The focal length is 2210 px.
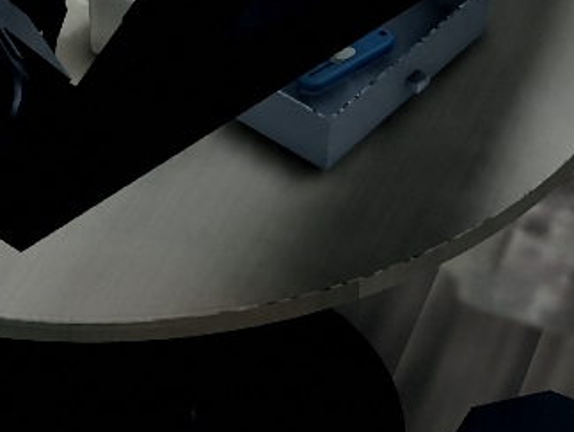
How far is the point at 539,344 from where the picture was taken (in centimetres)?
271.1

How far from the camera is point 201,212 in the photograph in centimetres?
182.1

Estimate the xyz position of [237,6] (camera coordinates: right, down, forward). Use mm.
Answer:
(-29, -120, 1268)

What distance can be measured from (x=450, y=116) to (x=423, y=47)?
0.212 ft

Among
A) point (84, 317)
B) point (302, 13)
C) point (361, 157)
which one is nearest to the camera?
point (302, 13)

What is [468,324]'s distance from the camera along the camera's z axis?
8.976ft

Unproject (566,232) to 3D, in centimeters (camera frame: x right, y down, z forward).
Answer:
(35.9, 2.1, 285.3)

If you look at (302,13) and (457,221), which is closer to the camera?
(302,13)

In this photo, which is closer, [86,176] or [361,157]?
[86,176]

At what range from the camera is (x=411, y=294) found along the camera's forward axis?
277.4cm

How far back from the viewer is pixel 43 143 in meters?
1.304

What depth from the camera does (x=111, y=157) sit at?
131.9cm

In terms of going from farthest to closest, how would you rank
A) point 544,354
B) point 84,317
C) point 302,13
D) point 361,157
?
1. point 544,354
2. point 361,157
3. point 84,317
4. point 302,13

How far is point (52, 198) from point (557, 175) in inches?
25.47

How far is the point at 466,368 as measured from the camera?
268.2cm

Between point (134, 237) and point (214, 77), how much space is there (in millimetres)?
528

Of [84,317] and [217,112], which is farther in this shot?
[84,317]

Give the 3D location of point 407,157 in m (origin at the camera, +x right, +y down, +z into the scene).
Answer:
(0.102, -0.050, 1.870)

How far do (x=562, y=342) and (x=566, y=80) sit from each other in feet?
2.704

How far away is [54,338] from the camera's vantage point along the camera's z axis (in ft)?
5.728

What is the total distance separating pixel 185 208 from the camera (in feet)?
5.985

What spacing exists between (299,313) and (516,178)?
22.8 centimetres

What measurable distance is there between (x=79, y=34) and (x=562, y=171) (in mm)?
453
